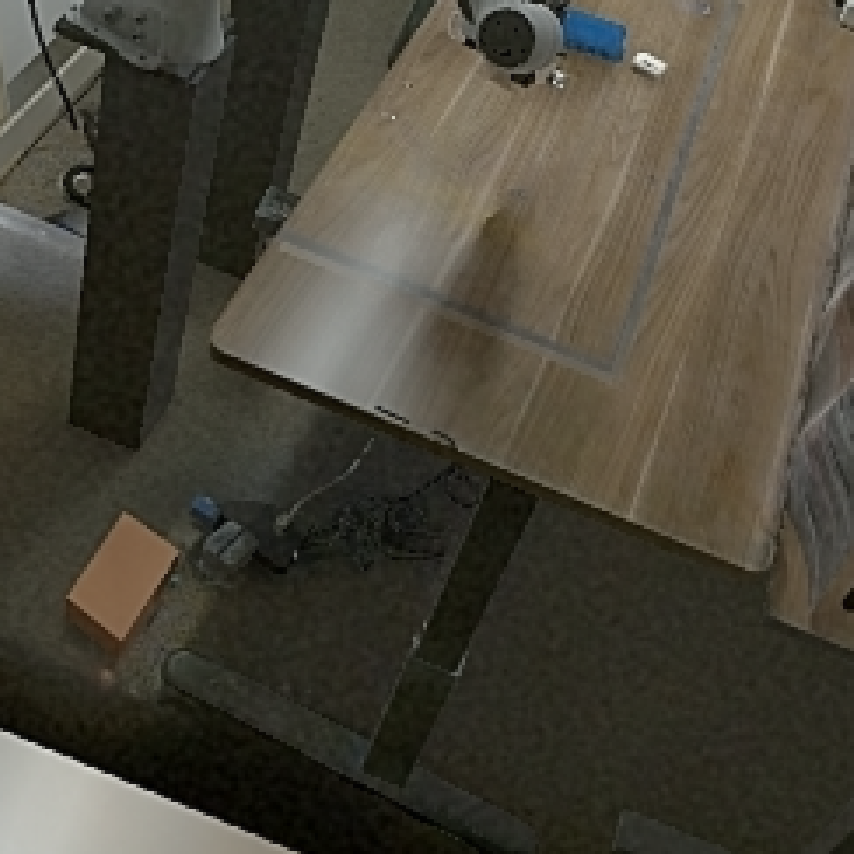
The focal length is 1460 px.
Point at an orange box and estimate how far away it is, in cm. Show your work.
Position in the image: (127, 586)
Edge pixels: (87, 635), (156, 532)
Span in pixels = sqrt((156 - 87)**2 + (635 - 532)**2) = 124 px
Physical span ~ 20.6 cm
Depth = focal length * physical span / span in pixels = 1460 * 20.6 / 124 = 242.5 cm
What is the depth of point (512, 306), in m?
1.961
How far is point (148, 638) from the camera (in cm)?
242.8
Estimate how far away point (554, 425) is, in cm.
183.5
